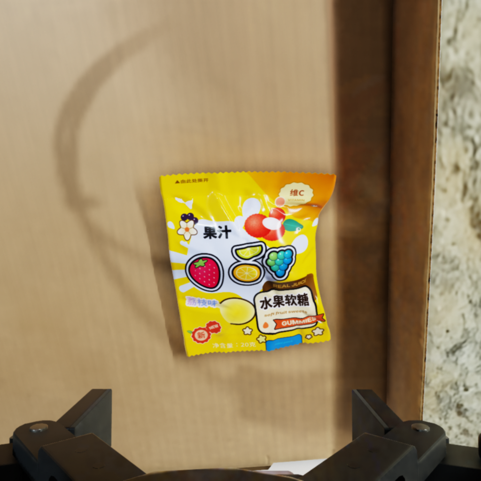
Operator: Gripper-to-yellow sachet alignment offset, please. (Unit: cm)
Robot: Adjust 0.4 cm to the right and 6.1 cm up.
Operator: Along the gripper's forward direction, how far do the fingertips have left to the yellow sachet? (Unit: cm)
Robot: About 5.6 cm, forward only.
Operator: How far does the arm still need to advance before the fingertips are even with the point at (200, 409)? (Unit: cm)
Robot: About 11.2 cm, forward only.
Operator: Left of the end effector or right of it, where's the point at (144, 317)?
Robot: For the point at (144, 317), it's left.
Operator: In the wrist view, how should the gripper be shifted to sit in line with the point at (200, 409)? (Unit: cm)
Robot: Move 2.3 cm to the left and 4.0 cm down to align with the point at (200, 409).
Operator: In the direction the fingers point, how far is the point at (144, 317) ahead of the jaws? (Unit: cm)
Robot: About 9.1 cm, forward only.
